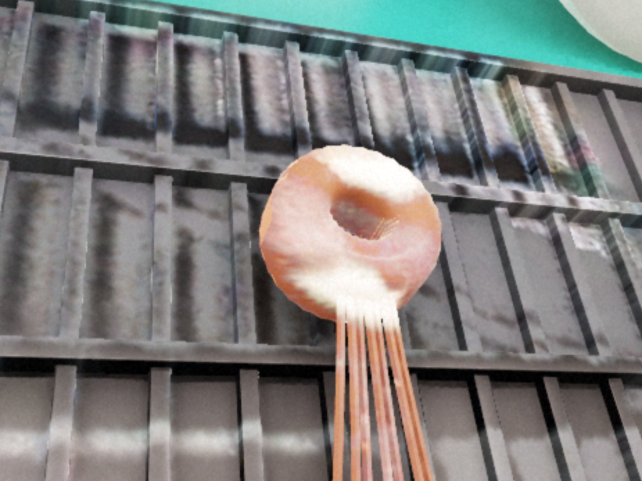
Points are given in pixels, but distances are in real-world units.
As the crow flies, the spot at (358, 338) to the spot at (343, 272) is 1.1cm.
The range from the camera to the copper coil seen at (323, 258) is 12.2cm.
The nearer to the camera, of the spot at (57, 440) and the spot at (258, 215), is the spot at (57, 440).
The camera is separated from the spot at (343, 272) by 12.1cm.
The spot at (358, 338) appears at a camera distance of 12.2cm.
